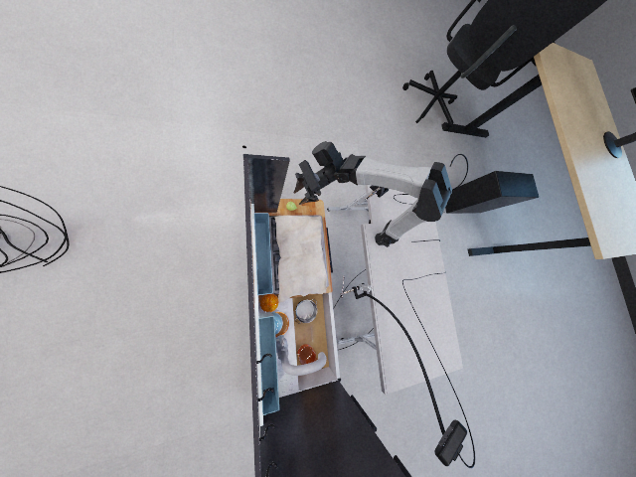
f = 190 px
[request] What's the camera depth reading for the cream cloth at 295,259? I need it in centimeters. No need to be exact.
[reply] 70 centimeters
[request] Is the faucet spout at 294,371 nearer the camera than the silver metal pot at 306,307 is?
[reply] Yes
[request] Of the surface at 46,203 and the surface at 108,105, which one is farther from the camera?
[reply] The surface at 108,105
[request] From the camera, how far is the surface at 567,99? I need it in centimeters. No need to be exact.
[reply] 122 centimeters
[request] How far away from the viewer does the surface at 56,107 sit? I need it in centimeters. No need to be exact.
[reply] 104 centimeters
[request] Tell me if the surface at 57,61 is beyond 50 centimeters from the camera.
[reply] Yes
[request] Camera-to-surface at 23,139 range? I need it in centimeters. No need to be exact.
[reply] 98 centimeters
